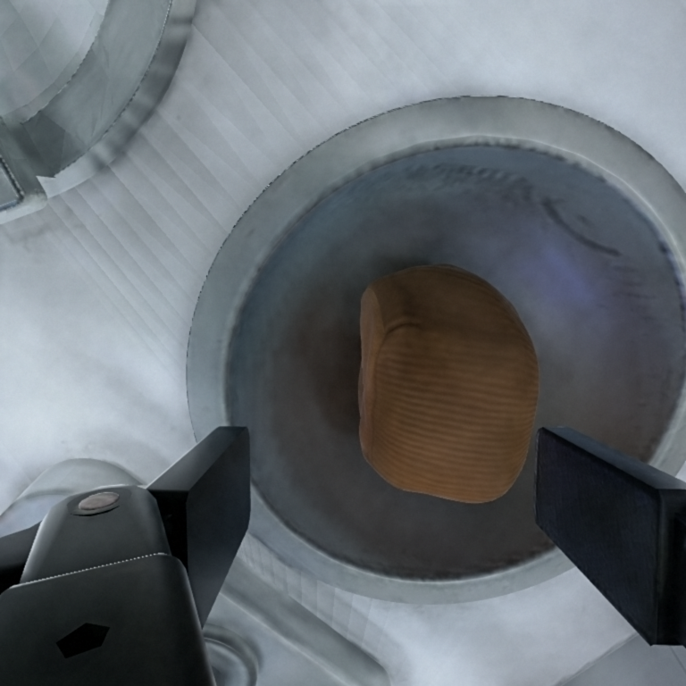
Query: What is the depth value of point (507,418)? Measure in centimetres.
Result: 12.9 centimetres, roughly.
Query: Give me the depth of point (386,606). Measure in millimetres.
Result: I'd say 162 millimetres.
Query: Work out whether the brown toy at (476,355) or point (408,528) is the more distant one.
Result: Point (408,528) lies farther out.
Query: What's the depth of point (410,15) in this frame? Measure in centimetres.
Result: I'd say 10.8 centimetres.
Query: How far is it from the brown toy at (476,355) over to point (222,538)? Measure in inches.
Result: Just about 3.4 inches.
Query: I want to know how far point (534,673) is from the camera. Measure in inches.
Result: Point (534,673) sits about 6.9 inches away.
